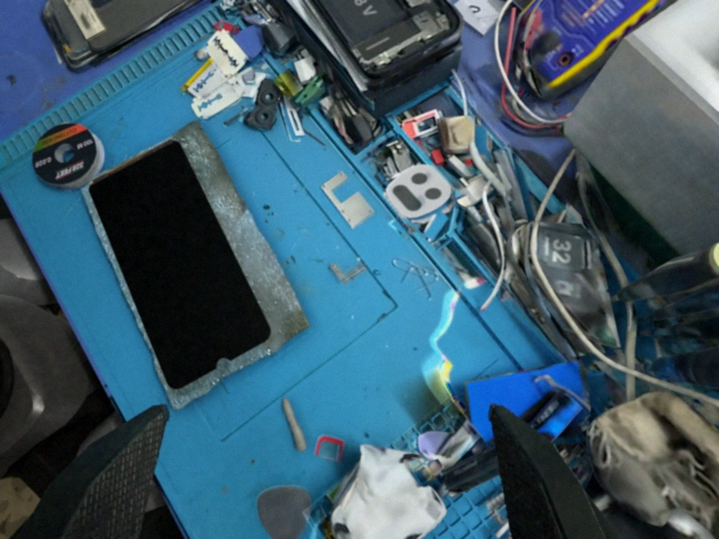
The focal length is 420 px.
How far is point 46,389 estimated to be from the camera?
1.044 feet

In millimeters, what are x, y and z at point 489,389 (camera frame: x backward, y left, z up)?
(-245, -75, -70)

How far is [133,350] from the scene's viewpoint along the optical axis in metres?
0.282

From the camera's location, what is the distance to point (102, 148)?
317 mm

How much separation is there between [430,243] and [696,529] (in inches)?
7.63

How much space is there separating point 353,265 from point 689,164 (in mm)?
184

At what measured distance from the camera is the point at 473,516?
244 millimetres

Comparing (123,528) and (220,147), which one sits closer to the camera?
(123,528)

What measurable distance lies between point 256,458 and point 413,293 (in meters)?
0.142

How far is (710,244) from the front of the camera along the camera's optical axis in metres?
0.194

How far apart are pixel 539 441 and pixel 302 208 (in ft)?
0.770

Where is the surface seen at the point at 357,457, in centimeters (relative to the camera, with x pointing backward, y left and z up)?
(-25.6, 0.1, -11.5)

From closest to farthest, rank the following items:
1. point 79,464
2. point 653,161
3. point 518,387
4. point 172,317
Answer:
point 79,464, point 653,161, point 518,387, point 172,317

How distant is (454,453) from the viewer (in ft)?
0.814

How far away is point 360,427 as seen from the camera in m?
0.259

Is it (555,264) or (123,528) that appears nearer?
(123,528)

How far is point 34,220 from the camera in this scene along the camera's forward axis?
31.1cm
